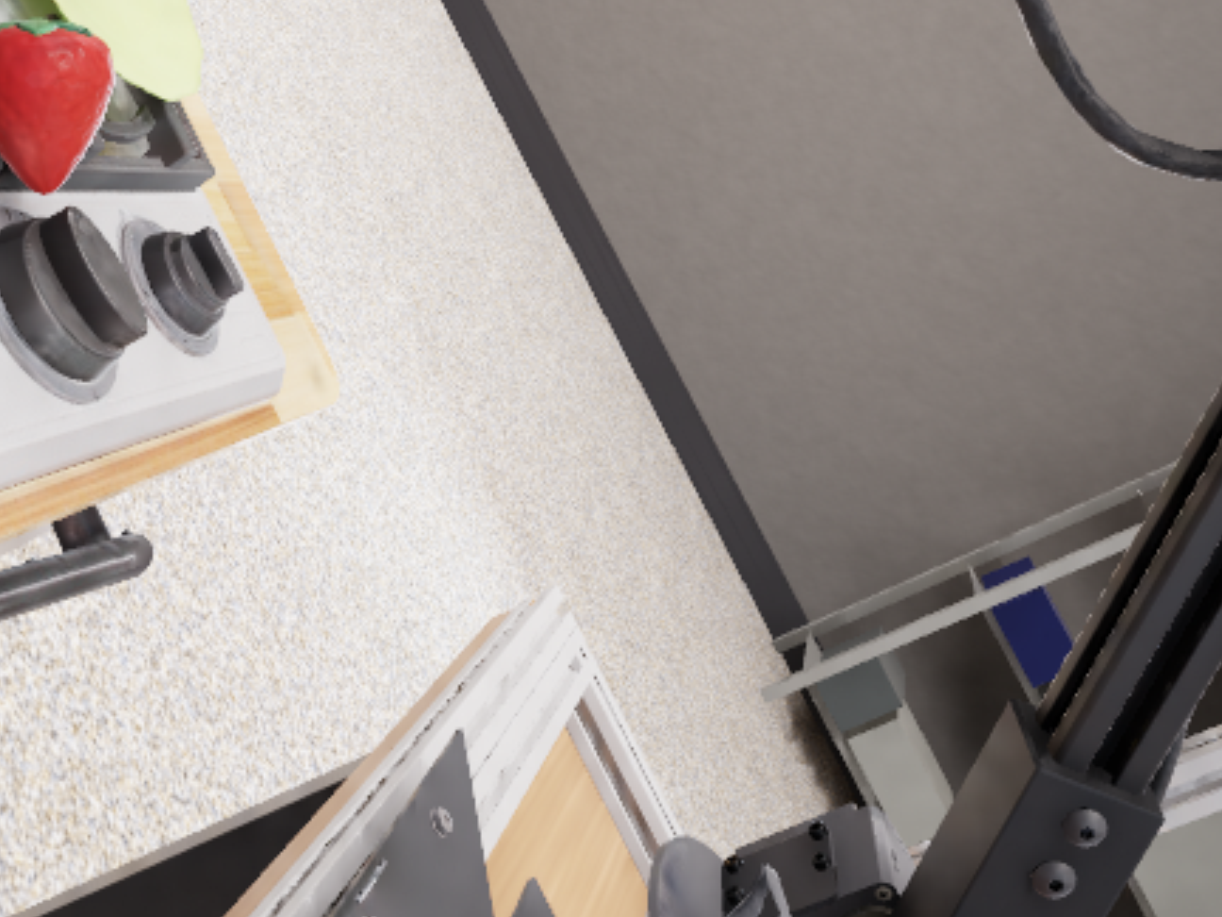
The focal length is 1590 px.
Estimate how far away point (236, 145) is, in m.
2.272
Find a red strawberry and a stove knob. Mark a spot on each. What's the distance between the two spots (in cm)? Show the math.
Red strawberry: pixel (60, 69), depth ~ 41.1 cm
Stove knob: pixel (91, 312), depth ~ 42.0 cm
Gap across the image ~ 6.3 cm
Depth gap = 42.0 - 41.1 = 0.9 cm
Total distance = sqrt(gap across the image**2 + depth gap**2) = sqrt(6.3**2 + 0.9**2) = 6.4 cm
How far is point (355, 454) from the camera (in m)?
2.107
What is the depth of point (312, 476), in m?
1.947
